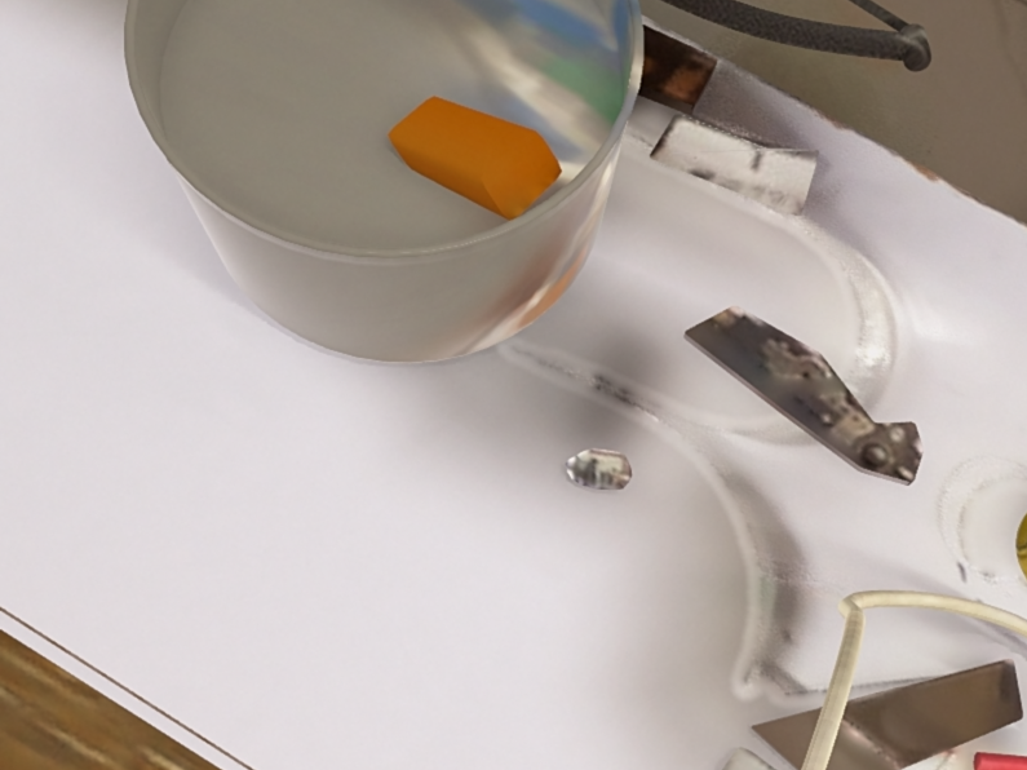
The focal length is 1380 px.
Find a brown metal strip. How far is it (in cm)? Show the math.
Location: (912, 730)
Edges: (900, 686), (930, 757)
Size in pixels = sqrt((930 - 900)^2 + (757 - 686)^2) = 77 px
Real size: about 1.8 cm
Distance = focal length * real size / size in pixels = 1380 * 1.8 / 77 = 32.3 cm
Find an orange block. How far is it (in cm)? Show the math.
Location: (454, 158)
Edges: (405, 117), (547, 188)
Size in pixels = sqrt((547 - 405)^2 + (188 - 117)^2) = 159 px
Real size: about 3.6 cm
Distance = focal length * real size / size in pixels = 1380 * 3.6 / 159 = 31.2 cm
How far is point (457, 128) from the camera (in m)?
0.320
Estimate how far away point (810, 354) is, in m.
0.372
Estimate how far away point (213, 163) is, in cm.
31.9
